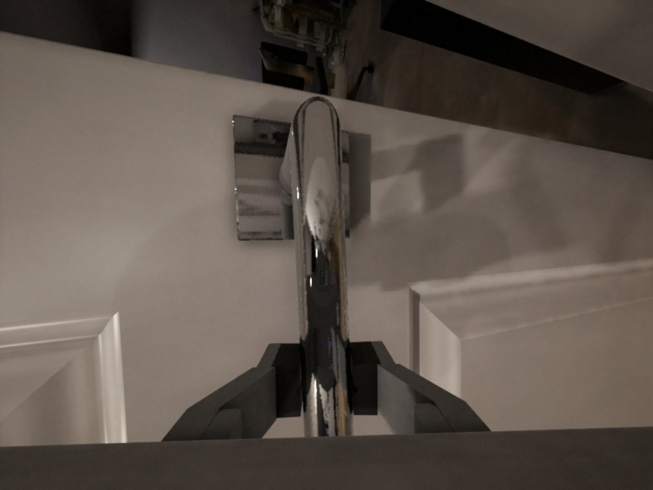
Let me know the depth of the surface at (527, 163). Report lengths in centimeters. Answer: About 17.7 centimeters from the camera.
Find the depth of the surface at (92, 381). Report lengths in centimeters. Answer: Approximately 10.1 centimeters.
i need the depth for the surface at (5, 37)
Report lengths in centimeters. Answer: 8.2 centimeters or so.
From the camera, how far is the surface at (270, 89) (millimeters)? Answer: The depth is 113 millimeters.
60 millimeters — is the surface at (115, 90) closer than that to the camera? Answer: no
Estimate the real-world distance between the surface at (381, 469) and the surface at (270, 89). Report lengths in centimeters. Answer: roughly 15.7 centimeters
